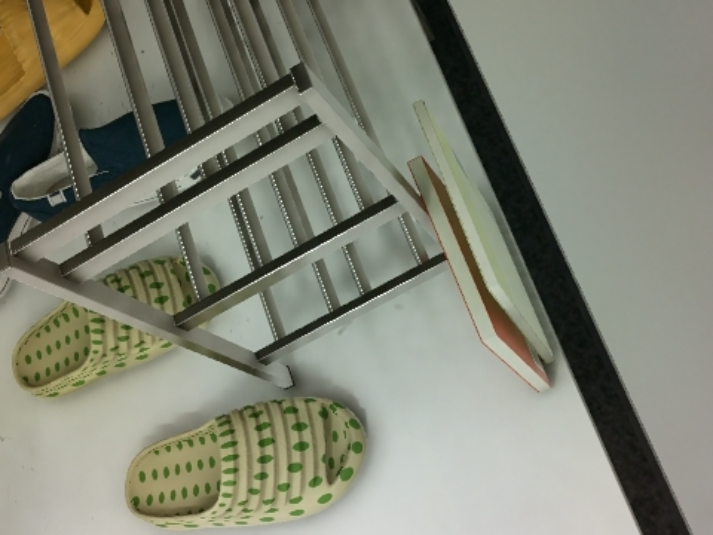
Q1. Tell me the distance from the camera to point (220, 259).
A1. 1031 mm

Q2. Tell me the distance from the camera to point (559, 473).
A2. 828 mm

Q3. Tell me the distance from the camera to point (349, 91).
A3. 937 mm

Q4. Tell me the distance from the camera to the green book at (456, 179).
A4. 697 mm

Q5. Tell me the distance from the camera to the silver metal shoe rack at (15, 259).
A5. 595 mm

